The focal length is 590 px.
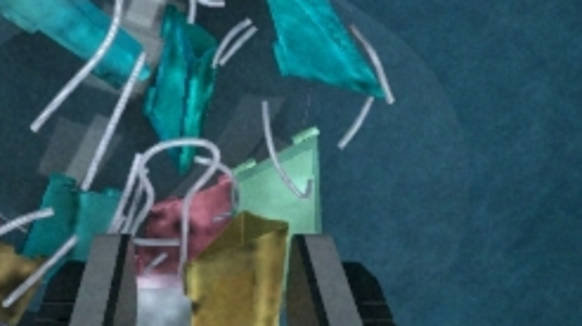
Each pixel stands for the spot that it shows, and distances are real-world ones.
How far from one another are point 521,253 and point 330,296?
0.158m

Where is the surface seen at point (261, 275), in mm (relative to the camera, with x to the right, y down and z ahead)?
(-7, 24, 128)

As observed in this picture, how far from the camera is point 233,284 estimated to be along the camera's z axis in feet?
0.420

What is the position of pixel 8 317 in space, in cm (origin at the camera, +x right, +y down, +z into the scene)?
(-6.1, 3.4, 12.1)

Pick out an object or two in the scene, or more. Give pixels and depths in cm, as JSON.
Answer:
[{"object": "yellow binder clip", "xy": [254, 249], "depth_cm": 12.5}]

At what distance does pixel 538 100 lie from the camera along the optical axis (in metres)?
0.197

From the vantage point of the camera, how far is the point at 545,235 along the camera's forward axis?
0.233 m

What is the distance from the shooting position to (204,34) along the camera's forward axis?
0.127 meters

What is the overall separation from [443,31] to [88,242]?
0.366ft

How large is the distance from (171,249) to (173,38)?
6.3 centimetres

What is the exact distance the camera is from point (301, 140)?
0.151m

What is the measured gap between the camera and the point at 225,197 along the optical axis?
0.163 m

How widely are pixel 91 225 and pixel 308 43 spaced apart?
7.5 centimetres

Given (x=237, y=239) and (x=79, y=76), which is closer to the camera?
(x=79, y=76)

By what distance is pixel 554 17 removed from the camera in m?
0.182

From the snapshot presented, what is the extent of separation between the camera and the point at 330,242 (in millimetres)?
109
